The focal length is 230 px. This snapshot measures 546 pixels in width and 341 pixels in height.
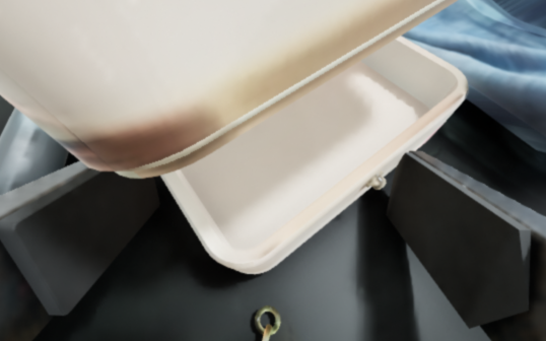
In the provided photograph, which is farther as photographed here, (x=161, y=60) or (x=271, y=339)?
(x=271, y=339)

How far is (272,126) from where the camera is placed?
0.088 meters

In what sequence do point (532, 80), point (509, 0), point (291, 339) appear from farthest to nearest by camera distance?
1. point (509, 0)
2. point (532, 80)
3. point (291, 339)

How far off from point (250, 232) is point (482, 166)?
0.100m

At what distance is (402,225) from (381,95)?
0.053 meters

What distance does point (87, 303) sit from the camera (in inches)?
2.64

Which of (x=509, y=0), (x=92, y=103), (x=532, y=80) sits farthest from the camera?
(x=509, y=0)

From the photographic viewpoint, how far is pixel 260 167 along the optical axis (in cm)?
8.0

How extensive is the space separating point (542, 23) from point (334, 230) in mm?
163

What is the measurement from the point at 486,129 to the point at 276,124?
0.331 ft

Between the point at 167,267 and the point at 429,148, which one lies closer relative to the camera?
the point at 167,267

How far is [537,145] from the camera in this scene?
94 mm

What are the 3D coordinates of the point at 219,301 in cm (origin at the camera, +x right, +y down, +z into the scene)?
(-1.6, 4.0, 6.7)

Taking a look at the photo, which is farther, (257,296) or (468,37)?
(468,37)

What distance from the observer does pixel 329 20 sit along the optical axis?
23 millimetres

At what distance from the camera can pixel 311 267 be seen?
0.073m

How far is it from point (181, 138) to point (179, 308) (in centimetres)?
6.6

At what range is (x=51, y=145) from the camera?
0.269 feet

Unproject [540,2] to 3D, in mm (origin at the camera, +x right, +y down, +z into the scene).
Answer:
(133, -83, 113)

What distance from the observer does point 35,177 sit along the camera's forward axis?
73 millimetres

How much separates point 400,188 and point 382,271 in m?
0.028

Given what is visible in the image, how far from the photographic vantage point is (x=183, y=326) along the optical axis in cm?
6.4

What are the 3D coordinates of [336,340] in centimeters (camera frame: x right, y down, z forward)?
(1.8, 4.8, 6.2)
